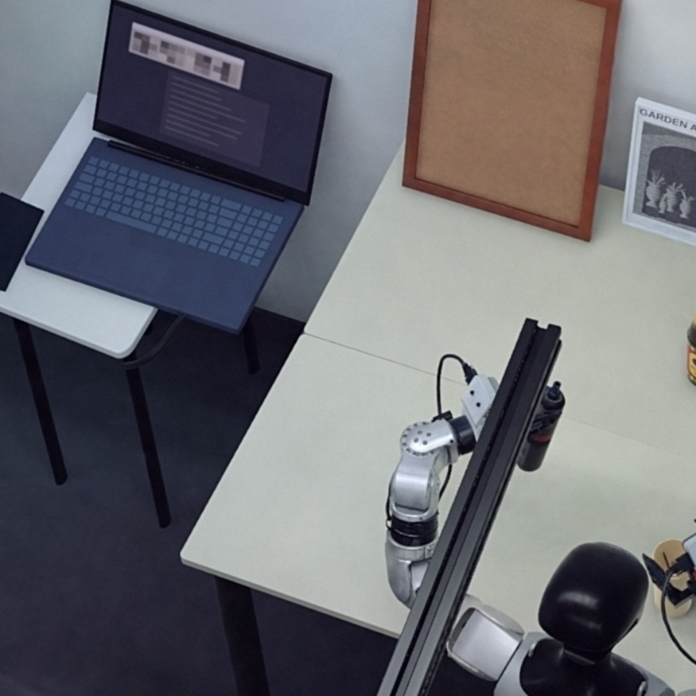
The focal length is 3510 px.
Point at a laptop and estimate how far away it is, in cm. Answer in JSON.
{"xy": [183, 110], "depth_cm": 529.8}
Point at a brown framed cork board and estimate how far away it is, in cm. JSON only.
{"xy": [473, 97], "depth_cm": 497.1}
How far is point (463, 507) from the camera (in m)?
3.589
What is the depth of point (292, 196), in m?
5.291
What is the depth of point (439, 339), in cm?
496.3
